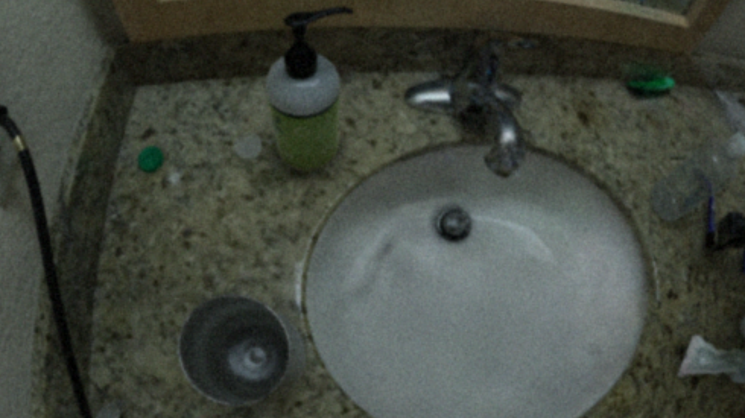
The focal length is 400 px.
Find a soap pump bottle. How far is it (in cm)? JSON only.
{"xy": [313, 125], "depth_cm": 35.6}
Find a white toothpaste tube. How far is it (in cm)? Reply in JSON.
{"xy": [701, 354], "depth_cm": 30.3}
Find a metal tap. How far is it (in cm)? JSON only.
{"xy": [437, 101], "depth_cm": 47.1}
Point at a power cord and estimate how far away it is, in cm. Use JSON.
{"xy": [58, 304], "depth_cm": 19.9}
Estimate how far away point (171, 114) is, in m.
0.463
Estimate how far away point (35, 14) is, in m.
0.275
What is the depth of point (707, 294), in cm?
36.0
